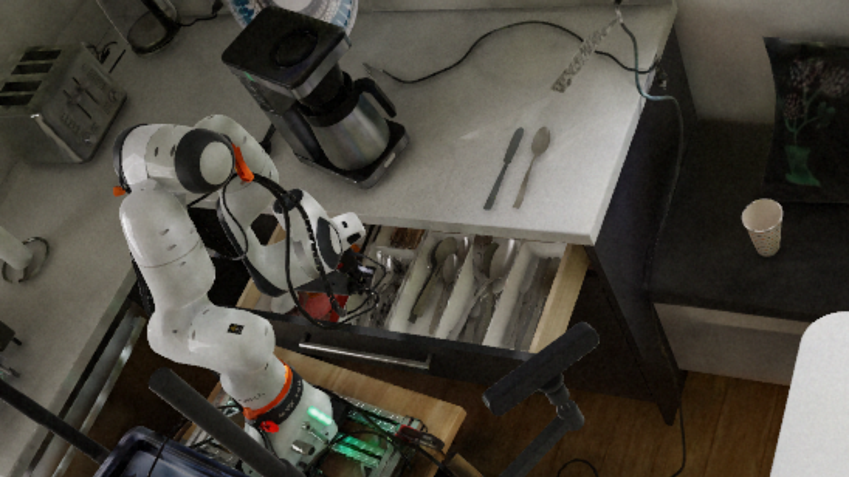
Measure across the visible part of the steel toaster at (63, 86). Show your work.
True size ≈ 31.4 cm
Opposite edges: (63, 43), (63, 163)
Size in pixels = 163 - 43 = 120 px
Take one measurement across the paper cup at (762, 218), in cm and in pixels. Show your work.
True size ≈ 12.9 cm
Opposite edges: (762, 198), (762, 255)
Size in pixels = 255 - 198 = 57 px
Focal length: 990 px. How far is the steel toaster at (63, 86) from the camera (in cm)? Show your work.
Distance from the camera = focal length * true size / size in pixels = 990 * 31.4 / 120 = 259.1 cm
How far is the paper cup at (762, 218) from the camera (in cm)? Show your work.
Distance from the camera = focal length * true size / size in pixels = 990 * 12.9 / 57 = 224.1 cm
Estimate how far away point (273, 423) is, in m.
1.88
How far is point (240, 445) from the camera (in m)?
1.41
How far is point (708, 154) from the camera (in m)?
2.43
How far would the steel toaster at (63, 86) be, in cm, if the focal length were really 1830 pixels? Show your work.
Distance from the camera = focal length * true size / size in pixels = 1830 * 31.4 / 120 = 478.9 cm
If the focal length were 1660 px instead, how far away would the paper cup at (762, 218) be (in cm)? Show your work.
Distance from the camera = focal length * true size / size in pixels = 1660 * 12.9 / 57 = 375.7 cm
